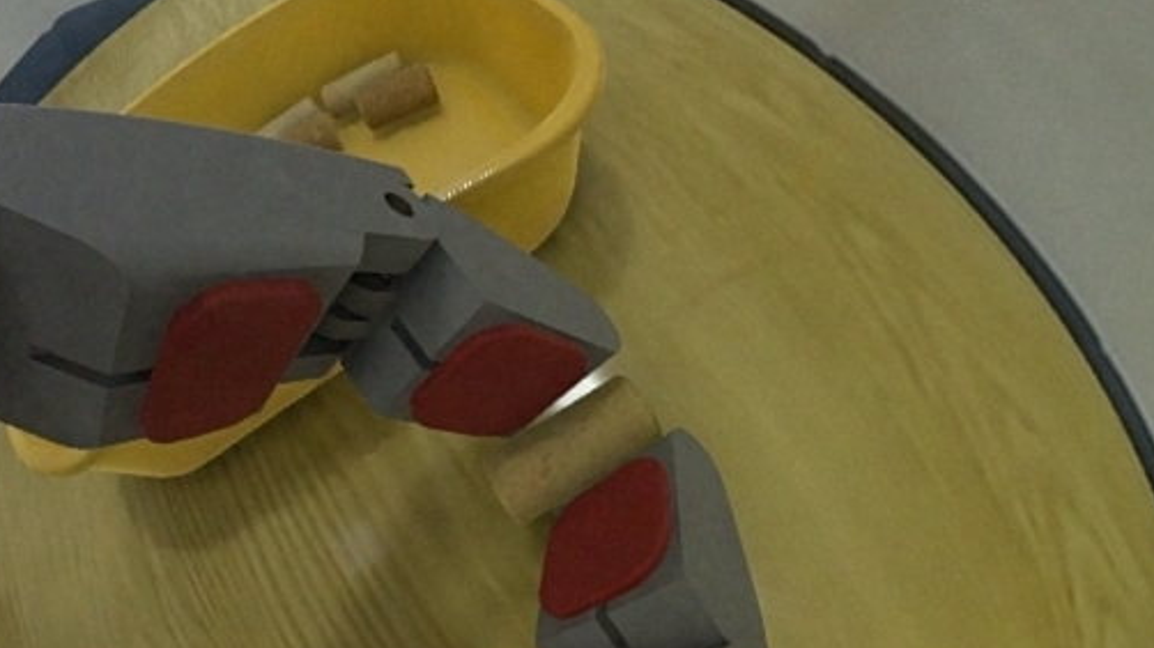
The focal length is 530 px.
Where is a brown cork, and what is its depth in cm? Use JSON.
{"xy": [389, 90], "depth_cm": 19.9}
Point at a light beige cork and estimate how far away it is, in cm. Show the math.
Position in the image: (610, 430)
Endpoints: (496, 496), (647, 402)
Apparent size = sqrt((647 - 496)^2 + (496 - 402)^2) = 178 px
True size: about 4.0 cm
Distance = focal length * true size / apparent size = 530 * 4.0 / 178 = 11.9 cm
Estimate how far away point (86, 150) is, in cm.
3.9
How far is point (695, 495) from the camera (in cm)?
9.4
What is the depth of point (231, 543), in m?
0.169
